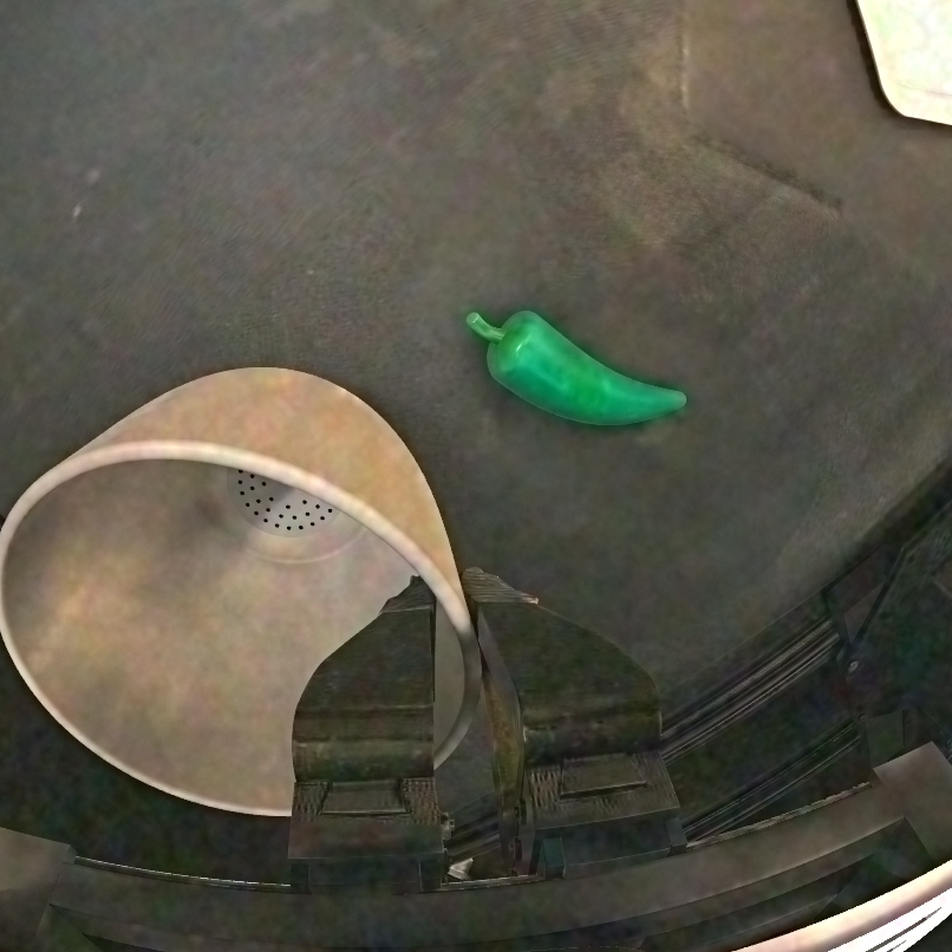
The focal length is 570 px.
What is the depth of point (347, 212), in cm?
19.6
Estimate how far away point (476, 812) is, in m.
0.360
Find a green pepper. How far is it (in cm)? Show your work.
Position in the image: (543, 365)
Edges: (548, 412), (581, 350)
Size in pixels = √((581 - 548)² + (412 - 350)²) = 70 px
Physical size ≈ 2.6 cm
Depth = focal length · physical size / size in pixels = 570 · 2.6 / 70 = 21.2 cm
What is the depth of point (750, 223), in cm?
20.1
